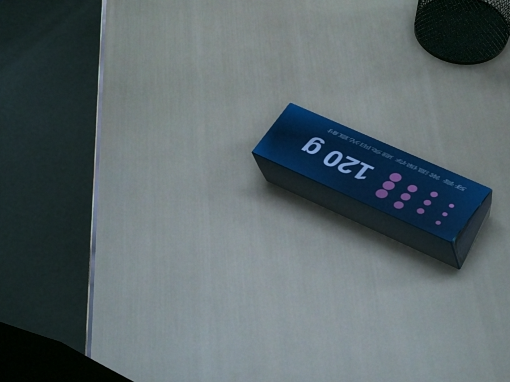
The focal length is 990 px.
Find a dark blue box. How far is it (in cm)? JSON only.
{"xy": [325, 179], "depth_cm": 70.7}
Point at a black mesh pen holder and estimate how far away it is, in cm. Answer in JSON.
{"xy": [440, 32], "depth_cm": 84.0}
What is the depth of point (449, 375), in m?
0.66
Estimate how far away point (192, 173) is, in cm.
75.4
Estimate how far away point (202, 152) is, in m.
0.77
